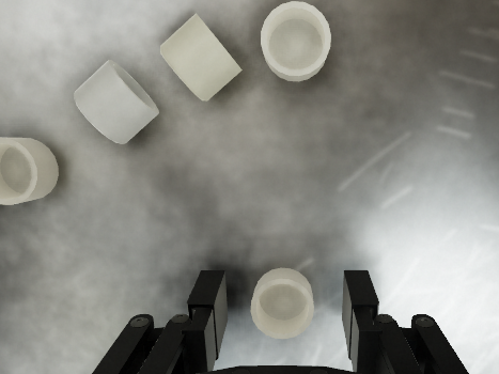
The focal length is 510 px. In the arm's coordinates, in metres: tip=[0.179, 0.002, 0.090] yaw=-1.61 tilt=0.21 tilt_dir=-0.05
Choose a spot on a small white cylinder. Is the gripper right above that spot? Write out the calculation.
Small white cylinder: pixel (293, 300)
Spot straight below the gripper: (285, 295)
Gap right in the picture ≈ 0.003 m
Gap up in the picture ≈ -0.002 m
Picture right, in the arm's axes = (cos(yaw), sin(yaw)) = (cos(-1.61), sin(-1.61)) = (-0.039, -0.999)
Picture up, in the arm's axes = (-sin(yaw), cos(yaw)) = (0.999, -0.039)
Move = gap right × picture right + gap up × picture up = 0.003 × (-0.039, -0.999) + (-0.002) × (0.999, -0.039) = (-0.002, -0.003) m
Target = tip + move = (0.179, 0.002) + (-0.002, -0.003) = (0.177, -0.001) m
Length of the move = √((-0.002)² + (-0.003)²) = 0.004 m
Lined up (within 0.02 m)? 0.004 < 0.02, so yes
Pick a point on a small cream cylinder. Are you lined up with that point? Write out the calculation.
Small cream cylinder: pixel (208, 67)
Spot straight below the gripper: (285, 295)
Gap right in the picture ≈ -0.019 m
Gap up in the picture ≈ 0.067 m
Picture right, in the arm's axes = (cos(yaw), sin(yaw)) = (cos(-1.61), sin(-1.61)) = (-0.039, -0.999)
Picture up, in the arm's axes = (-sin(yaw), cos(yaw)) = (0.999, -0.039)
Move = gap right × picture right + gap up × picture up = -0.019 × (-0.039, -0.999) + 0.067 × (0.999, -0.039) = (0.068, 0.016) m
Target = tip + move = (0.179, 0.002) + (0.068, 0.016) = (0.247, 0.018) m
Length of the move = √(0.068² + 0.016²) = 0.070 m
Lined up (within 0.02 m)? 0.070 ≥ 0.02, so no
